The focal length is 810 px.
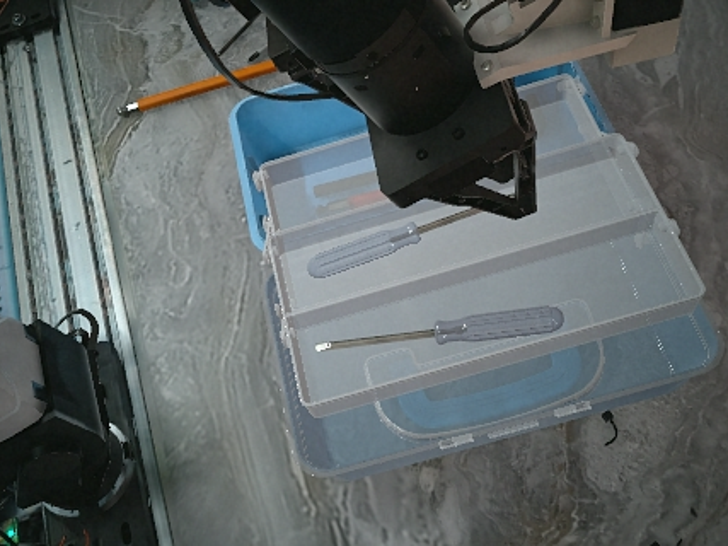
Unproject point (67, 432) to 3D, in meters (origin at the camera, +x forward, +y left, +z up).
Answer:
(0.454, 0.167, -0.090)

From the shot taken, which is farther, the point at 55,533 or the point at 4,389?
the point at 55,533

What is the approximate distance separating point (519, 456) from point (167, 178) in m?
0.390

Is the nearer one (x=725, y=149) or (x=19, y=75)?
(x=725, y=149)

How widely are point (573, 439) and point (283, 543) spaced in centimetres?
20.4

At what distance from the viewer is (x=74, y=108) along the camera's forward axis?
2.636 ft

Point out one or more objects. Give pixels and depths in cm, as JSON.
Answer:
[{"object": "clear handled screwdriver", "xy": [326, 268], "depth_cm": 50.3}]

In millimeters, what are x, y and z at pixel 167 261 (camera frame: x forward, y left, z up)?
(676, 164, 9)

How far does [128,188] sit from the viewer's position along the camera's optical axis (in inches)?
28.53

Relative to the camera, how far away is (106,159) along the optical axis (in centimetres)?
74.8

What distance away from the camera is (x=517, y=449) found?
54.5 centimetres

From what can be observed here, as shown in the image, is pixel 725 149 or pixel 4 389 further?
pixel 725 149

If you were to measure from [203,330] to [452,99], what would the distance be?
0.352 meters

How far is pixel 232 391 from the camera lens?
60.4 centimetres

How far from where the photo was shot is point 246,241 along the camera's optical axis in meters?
0.672

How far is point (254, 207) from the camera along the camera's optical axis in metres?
0.605

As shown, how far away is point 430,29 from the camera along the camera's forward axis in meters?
0.324

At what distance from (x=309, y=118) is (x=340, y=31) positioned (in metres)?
0.380
